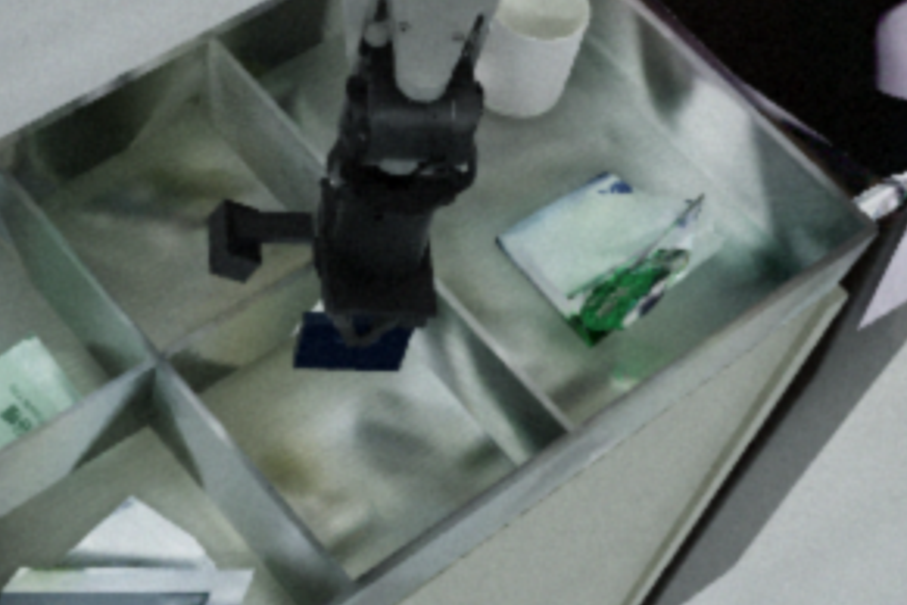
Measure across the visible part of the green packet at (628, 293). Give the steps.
Real size ≈ 9.0 cm
Edge pixels: (589, 327), (682, 249)
Size in pixels = √((682 − 589)² + (327 − 249)²) = 121 px
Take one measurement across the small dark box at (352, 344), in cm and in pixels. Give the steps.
Real size ≈ 7.5 cm
Edge pixels: (296, 338), (404, 351)
Size in pixels = √((404 − 296)² + (351 − 338)²) = 109 px
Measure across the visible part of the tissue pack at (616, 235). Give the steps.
Real size ≈ 13.0 cm
Edge pixels: (542, 294), (667, 196)
Size in pixels = √((667 − 542)² + (294 − 196)²) = 159 px
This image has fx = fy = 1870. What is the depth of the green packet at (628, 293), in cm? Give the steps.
Depth = focal length × real size / size in pixels = 1870 × 9.0 / 121 = 139.1 cm
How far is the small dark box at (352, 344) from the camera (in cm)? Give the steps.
Depth = focal length × real size / size in pixels = 1870 × 7.5 / 109 = 128.7 cm
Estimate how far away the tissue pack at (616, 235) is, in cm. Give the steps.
Depth = focal length × real size / size in pixels = 1870 × 13.0 / 159 = 152.9 cm
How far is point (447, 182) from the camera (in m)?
1.10
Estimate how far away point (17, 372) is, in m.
1.36
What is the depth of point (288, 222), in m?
1.13
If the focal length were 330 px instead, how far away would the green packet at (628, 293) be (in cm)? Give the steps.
Depth = focal length × real size / size in pixels = 330 × 9.0 / 121 = 24.5 cm
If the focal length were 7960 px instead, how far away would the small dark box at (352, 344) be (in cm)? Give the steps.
Depth = focal length × real size / size in pixels = 7960 × 7.5 / 109 = 547.7 cm
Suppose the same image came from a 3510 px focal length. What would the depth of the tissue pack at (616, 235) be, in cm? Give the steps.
Depth = focal length × real size / size in pixels = 3510 × 13.0 / 159 = 287.0 cm
